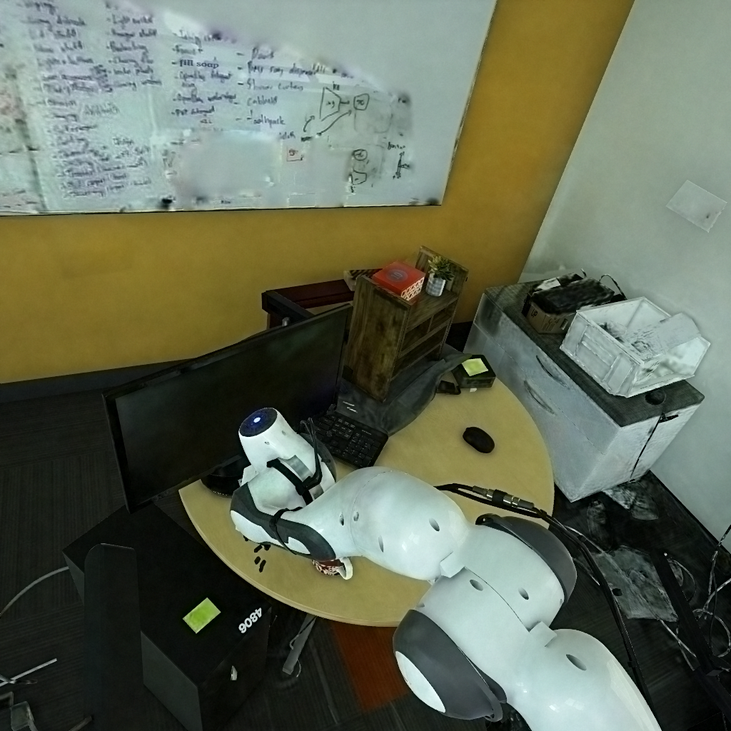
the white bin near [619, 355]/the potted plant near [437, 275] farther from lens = The white bin.
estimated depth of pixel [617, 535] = 2.26m.
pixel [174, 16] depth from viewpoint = 1.60m.
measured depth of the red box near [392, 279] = 1.41m.
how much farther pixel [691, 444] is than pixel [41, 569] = 0.49m.
